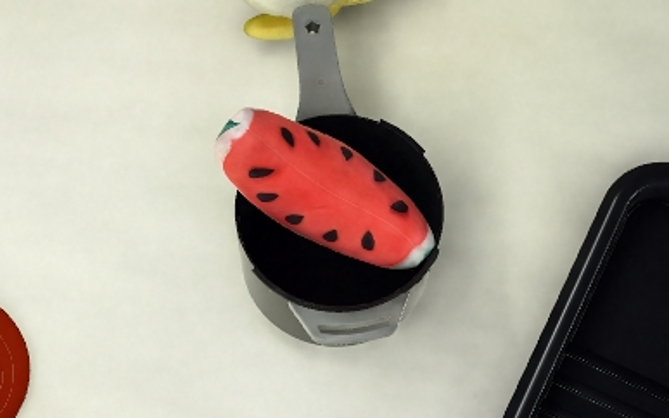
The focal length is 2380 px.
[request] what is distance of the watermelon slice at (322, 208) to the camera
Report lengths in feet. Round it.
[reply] 4ft.
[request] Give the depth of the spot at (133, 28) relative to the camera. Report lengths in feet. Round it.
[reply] 5ft.
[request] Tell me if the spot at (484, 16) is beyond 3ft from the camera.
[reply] Yes.
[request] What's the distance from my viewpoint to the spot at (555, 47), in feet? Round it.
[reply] 5ft.
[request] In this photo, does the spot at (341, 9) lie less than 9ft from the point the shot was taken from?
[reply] Yes.
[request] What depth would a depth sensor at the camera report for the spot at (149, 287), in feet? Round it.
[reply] 4ft.
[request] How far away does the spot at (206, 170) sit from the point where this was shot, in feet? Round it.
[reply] 5ft.
